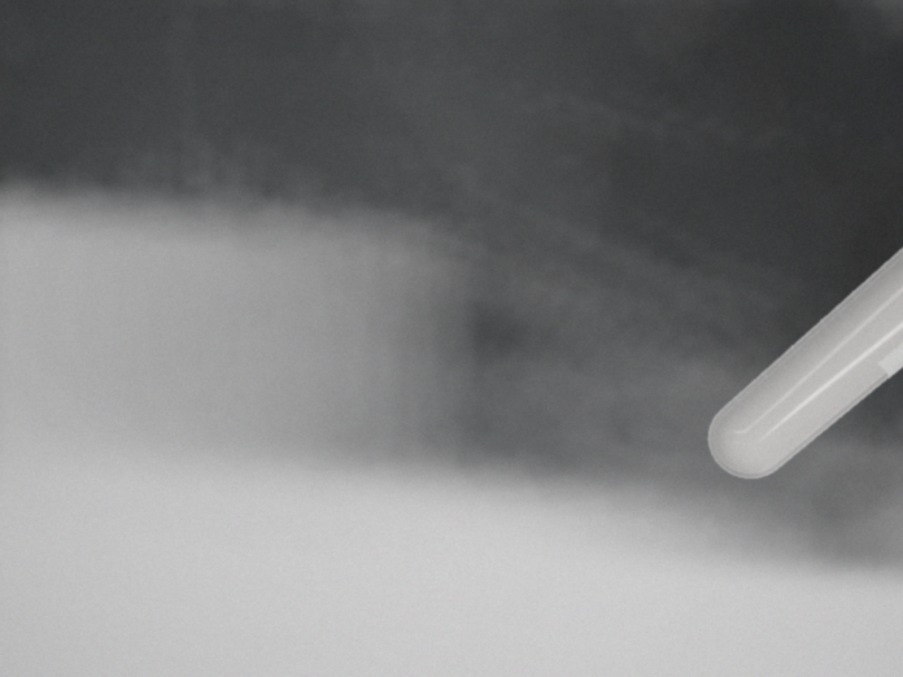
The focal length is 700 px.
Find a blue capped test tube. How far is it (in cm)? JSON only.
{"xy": [847, 337], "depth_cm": 12.0}
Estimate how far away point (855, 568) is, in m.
0.149
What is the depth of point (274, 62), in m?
0.122
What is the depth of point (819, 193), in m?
0.127
